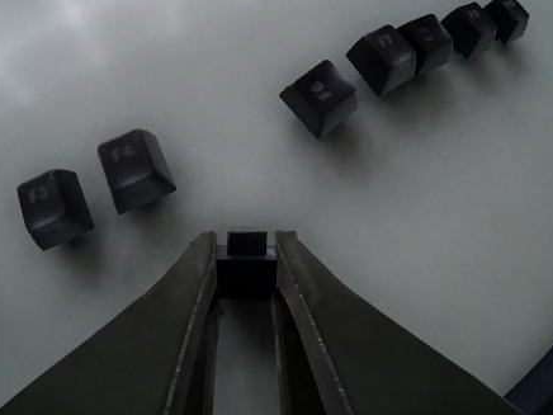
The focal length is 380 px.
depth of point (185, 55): 11 centimeters.
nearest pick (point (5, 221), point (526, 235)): Point (5, 221).
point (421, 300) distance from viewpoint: 10 centimeters.
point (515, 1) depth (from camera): 11 centimeters.
